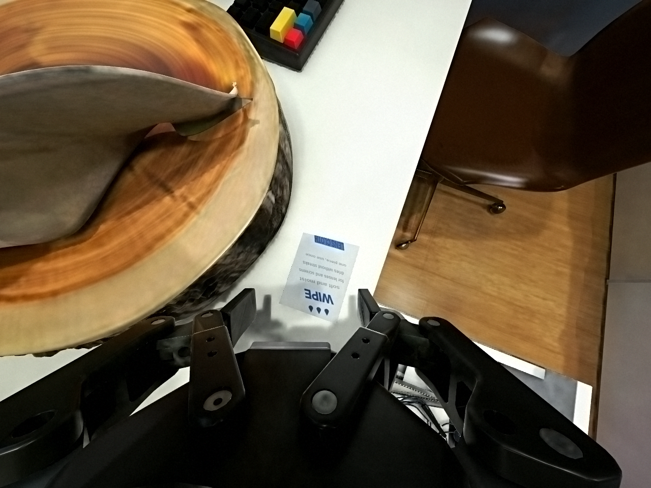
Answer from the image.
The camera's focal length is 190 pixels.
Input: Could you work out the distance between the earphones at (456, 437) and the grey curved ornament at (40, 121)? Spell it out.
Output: Five hundred six millimetres.
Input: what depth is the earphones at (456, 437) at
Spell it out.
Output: Two hundred seventy-seven millimetres.
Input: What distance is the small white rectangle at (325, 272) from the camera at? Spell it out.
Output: One hundred ninety-two millimetres.
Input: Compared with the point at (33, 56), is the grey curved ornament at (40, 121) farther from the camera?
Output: No.
